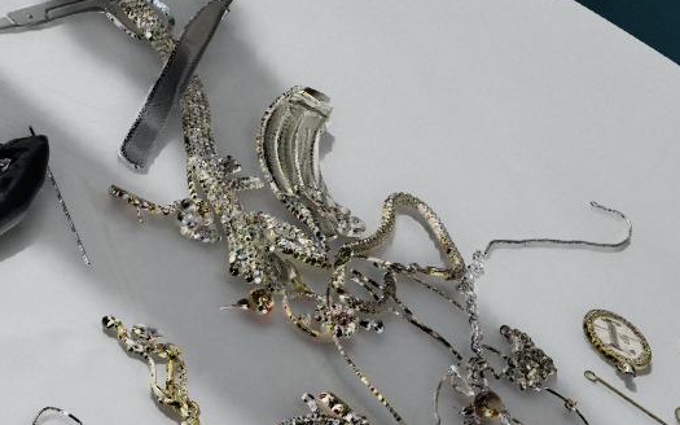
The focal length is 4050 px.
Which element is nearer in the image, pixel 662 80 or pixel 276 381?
pixel 276 381

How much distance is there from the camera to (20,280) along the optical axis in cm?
116.7

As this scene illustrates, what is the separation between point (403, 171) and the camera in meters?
1.323

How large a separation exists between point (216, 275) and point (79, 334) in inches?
2.84

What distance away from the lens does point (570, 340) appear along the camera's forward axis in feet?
4.258

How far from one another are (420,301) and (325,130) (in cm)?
7.9

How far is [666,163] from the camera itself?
1419 mm

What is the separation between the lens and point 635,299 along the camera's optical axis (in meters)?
1.338

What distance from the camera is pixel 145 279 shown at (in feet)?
3.938

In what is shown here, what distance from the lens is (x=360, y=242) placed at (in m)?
1.268

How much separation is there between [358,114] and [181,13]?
67 mm

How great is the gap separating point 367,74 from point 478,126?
43 millimetres

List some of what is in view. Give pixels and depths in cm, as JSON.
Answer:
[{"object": "long grey curved tweezers", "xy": [154, 101], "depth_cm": 126.5}, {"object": "short gold chain bracelet", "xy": [150, 332], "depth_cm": 117.3}]

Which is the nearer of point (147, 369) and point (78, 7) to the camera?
point (147, 369)

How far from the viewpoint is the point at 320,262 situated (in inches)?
49.11

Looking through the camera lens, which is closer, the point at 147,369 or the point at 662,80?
the point at 147,369

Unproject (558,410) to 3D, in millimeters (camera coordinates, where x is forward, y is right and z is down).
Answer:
(1263, 68, 62)

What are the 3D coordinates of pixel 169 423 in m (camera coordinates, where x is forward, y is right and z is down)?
(1.152, -0.049, 0.060)
